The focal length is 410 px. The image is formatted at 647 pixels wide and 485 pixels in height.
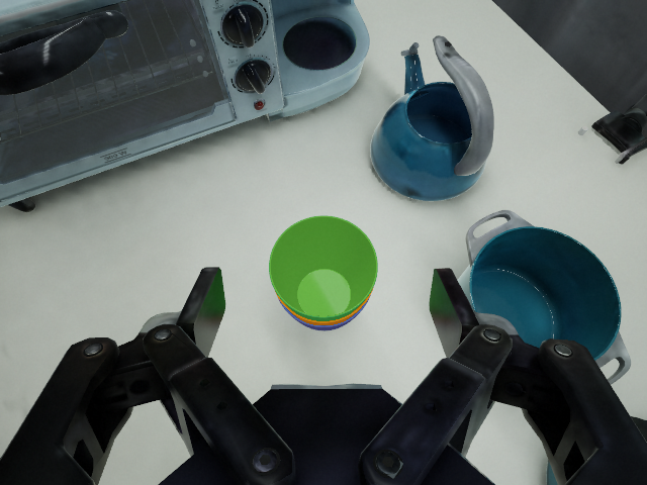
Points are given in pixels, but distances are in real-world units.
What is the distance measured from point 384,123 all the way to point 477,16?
0.266 metres

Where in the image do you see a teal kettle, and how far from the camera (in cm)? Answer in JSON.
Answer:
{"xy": [446, 132], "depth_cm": 47.1}

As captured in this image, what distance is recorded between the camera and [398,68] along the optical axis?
514mm

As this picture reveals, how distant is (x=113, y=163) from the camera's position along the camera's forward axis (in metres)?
0.417

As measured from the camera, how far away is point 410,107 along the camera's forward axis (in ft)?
1.538

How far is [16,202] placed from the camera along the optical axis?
0.418m

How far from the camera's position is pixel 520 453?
345mm

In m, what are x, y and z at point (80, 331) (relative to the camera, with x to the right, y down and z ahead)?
(-0.230, 0.085, 0.388)

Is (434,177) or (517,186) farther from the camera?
(517,186)

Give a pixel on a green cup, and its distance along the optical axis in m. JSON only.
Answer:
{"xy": [339, 277], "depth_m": 0.370}

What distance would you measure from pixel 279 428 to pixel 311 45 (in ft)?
1.501

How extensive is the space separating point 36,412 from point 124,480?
30.2 cm

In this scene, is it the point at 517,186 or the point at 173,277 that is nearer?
the point at 173,277

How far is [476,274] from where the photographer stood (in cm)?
40.4

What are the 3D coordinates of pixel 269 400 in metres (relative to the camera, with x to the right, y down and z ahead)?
(-0.014, 0.041, 0.107)

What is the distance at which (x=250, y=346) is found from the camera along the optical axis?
38.1 cm

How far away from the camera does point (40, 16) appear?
276mm

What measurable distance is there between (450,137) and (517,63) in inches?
6.00

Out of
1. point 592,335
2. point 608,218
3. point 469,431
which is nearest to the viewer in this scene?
point 469,431
